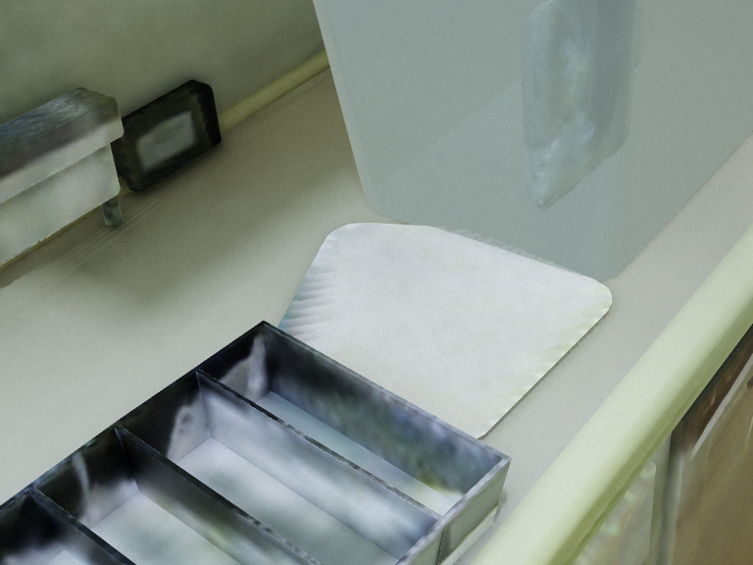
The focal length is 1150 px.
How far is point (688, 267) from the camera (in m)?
0.859
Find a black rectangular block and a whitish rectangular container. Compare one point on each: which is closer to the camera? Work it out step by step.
Black rectangular block: pixel (191, 124), depth: about 102.8 cm
Whitish rectangular container: pixel (41, 167), depth: about 85.7 cm
Comparison: 85.7 < 102.8
Closer: whitish rectangular container
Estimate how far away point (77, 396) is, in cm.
79.1
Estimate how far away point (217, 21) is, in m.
1.048
